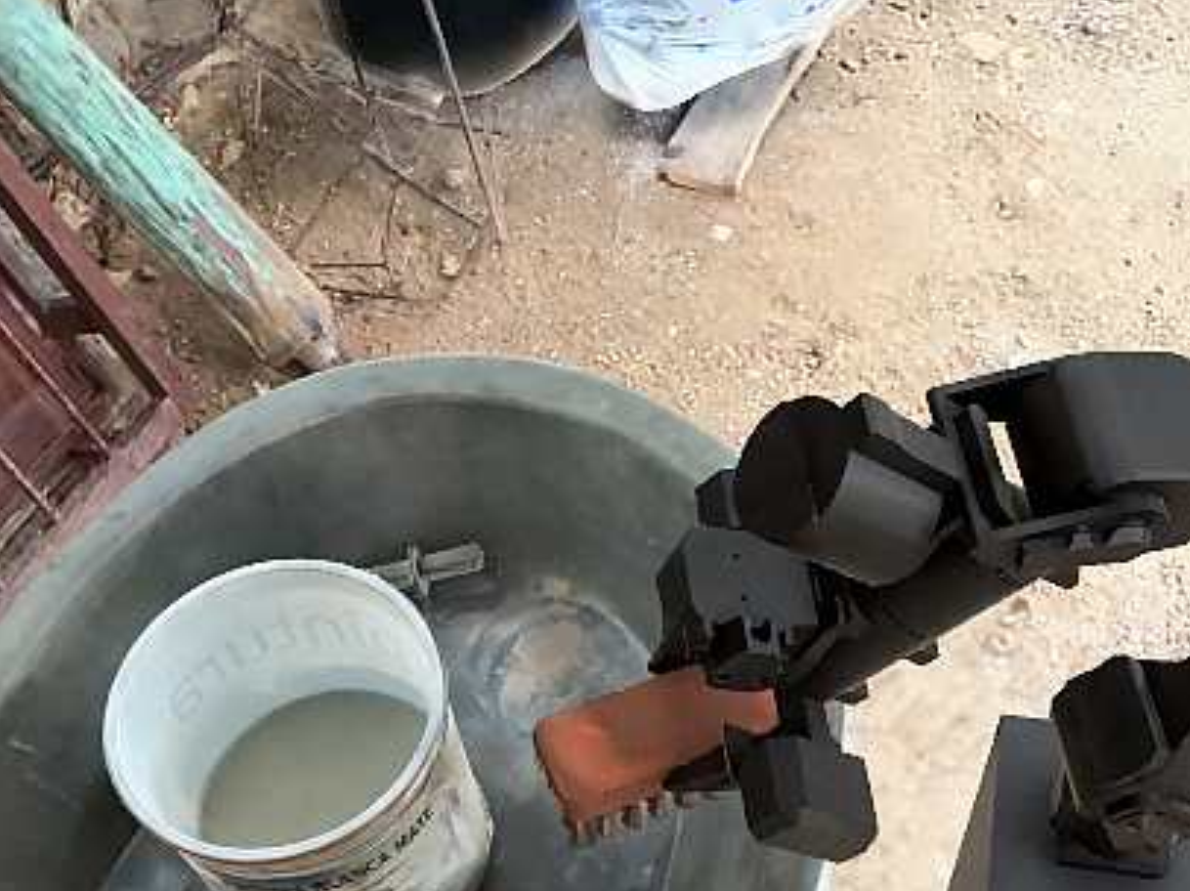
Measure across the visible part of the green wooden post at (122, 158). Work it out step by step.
Real size: about 12.4 cm
Opposite edges: (93, 187), (158, 123)
Apparent size = sqrt((158 - 93)^2 + (187 - 123)^2) = 91 px
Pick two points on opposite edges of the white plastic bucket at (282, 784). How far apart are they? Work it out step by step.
Real size: about 17.1 cm
Opposite edges: (200, 876), (434, 636)
Apparent size = sqrt((434 - 200)^2 + (876 - 636)^2) = 335 px
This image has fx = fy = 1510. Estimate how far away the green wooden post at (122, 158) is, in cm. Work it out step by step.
Depth = focal length * real size / apparent size = 1510 * 12.4 / 91 = 205.8 cm
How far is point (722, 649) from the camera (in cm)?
60.2
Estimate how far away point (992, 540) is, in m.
0.552
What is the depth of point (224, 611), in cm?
83.0
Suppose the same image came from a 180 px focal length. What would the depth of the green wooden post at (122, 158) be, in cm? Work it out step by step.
Depth = focal length * real size / apparent size = 180 * 12.4 / 91 = 24.5 cm
